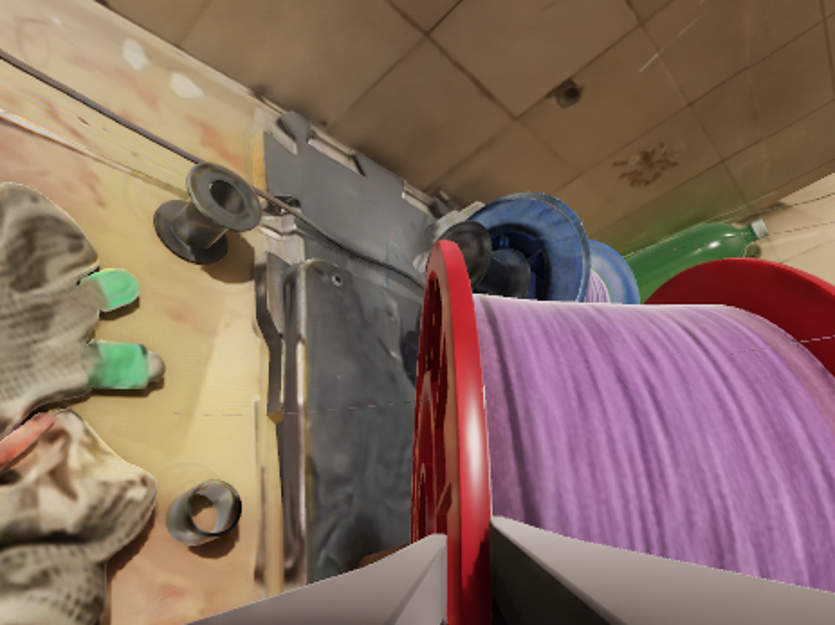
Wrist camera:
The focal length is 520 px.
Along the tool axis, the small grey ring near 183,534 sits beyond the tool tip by 19.2 cm.
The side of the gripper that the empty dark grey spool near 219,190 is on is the left.
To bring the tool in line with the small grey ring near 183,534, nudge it left.
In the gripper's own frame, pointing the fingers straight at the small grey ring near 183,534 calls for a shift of 15.7 cm left and 9.4 cm down.
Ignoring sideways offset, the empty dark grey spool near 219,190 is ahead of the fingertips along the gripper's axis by 30.1 cm.
